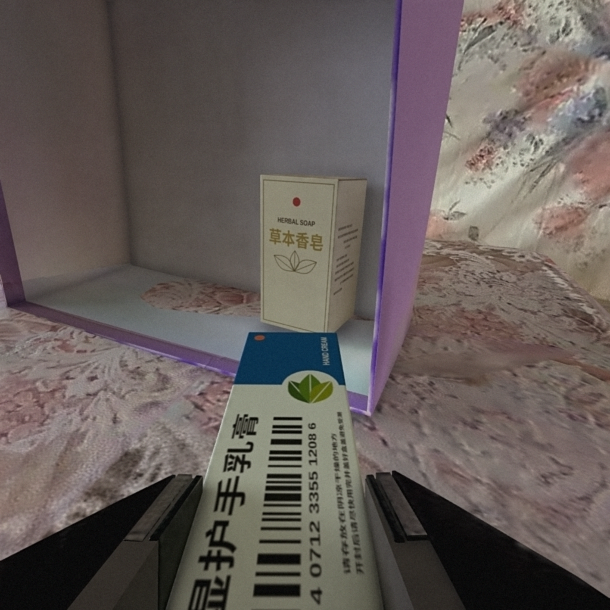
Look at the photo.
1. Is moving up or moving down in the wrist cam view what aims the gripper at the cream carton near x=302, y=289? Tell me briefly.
Up, as the camera sees it.
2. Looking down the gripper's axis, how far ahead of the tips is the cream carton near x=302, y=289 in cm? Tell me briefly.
15.6 centimetres along the approach axis.
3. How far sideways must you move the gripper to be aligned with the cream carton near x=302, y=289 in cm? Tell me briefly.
Approximately 0.3 centimetres to the right.
